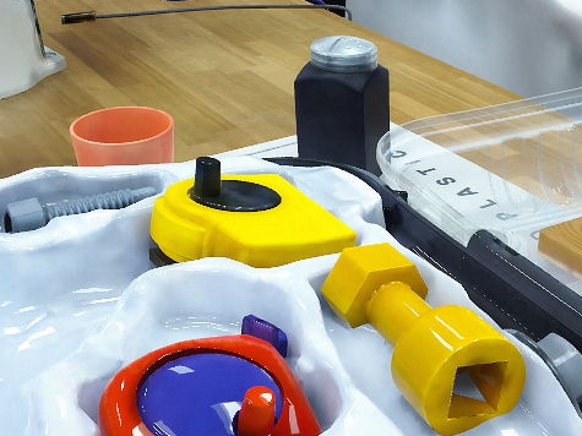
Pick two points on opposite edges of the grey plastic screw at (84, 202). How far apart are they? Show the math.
Physical size ≈ 5.0 cm
Endpoints: (3, 220), (153, 187)
Size in the image = √((153 − 3)² + (220 − 187)²) = 154 px
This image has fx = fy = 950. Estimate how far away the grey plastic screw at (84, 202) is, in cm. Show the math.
Depth = focal length × physical size ÷ size in the image = 950 × 5.0 ÷ 154 = 30.8 cm
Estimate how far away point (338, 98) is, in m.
0.43
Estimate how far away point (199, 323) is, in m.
0.29
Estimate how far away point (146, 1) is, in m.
1.20
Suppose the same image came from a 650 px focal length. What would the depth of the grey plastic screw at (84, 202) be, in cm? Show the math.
Depth = focal length × physical size ÷ size in the image = 650 × 5.0 ÷ 154 = 21.1 cm
